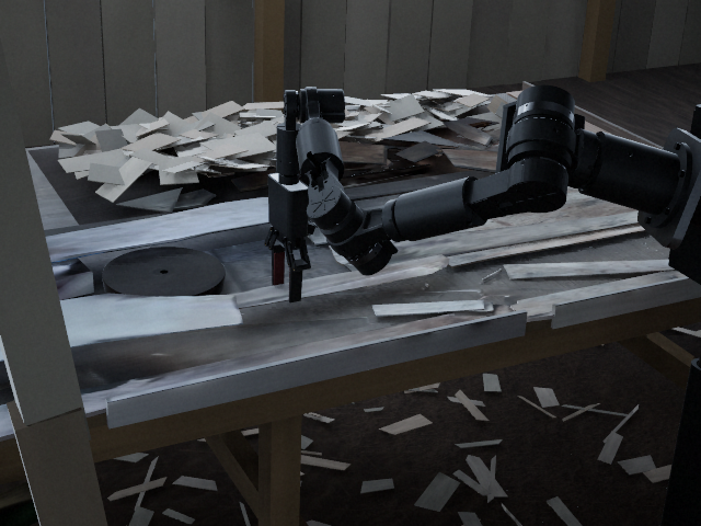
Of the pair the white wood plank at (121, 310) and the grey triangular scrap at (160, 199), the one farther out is the grey triangular scrap.
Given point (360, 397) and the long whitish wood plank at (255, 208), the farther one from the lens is the long whitish wood plank at (255, 208).
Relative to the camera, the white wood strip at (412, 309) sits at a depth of 2.20 m.
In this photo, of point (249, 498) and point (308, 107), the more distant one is point (249, 498).
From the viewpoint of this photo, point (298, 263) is 2.12 m away.
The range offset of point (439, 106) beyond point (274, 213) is 1.05 m.
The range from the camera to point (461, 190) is 1.67 m.
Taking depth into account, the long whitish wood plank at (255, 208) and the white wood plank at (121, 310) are 0.56 m apart.
